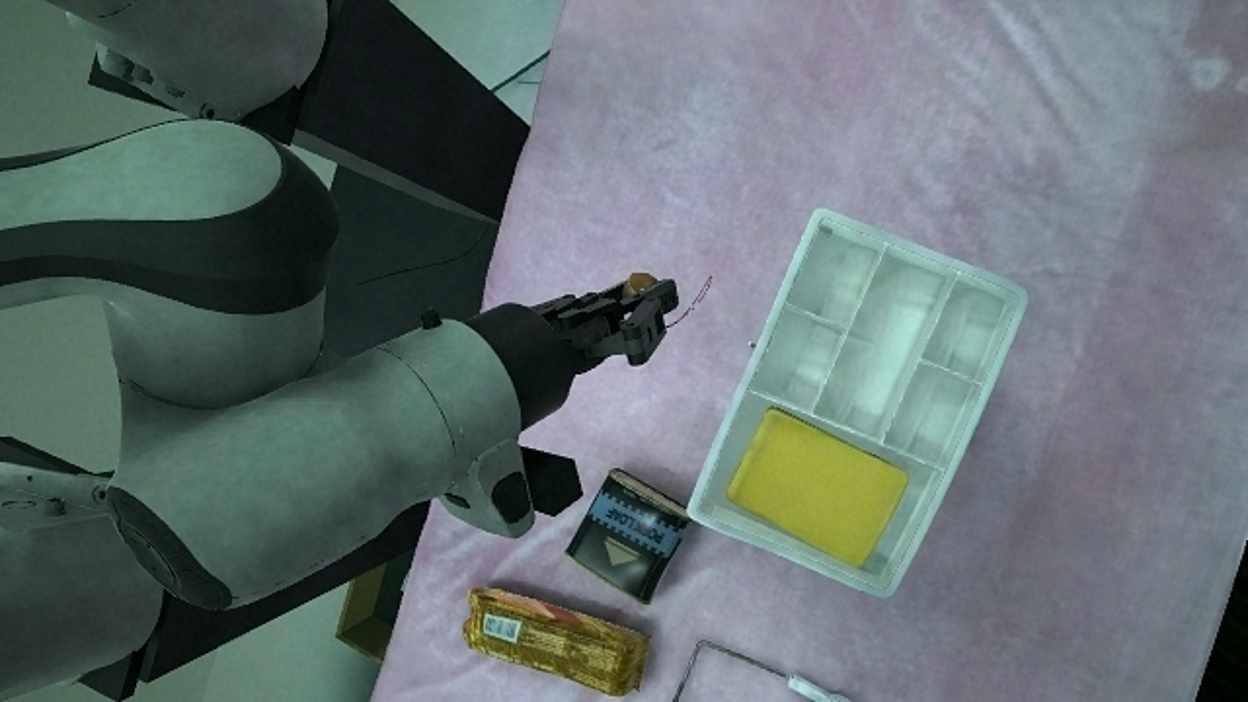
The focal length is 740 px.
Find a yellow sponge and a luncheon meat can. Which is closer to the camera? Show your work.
Yellow sponge: at (819, 478), depth: about 46.1 cm
Luncheon meat can: at (642, 552), depth: about 67.5 cm
Depths: 46.1 < 67.5
Closer to the camera: yellow sponge
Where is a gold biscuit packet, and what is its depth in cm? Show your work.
Location: (527, 636)
Opposite edges: (470, 613), (643, 670)
Size in pixels = sqrt((643 - 470)^2 + (670 - 613)^2) = 182 px
Actual size: about 17.5 cm
Depth = focal length * actual size / size in pixels = 740 * 17.5 / 182 = 71.2 cm
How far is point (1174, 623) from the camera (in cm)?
62.3
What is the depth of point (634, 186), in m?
0.729
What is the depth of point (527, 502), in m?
0.429
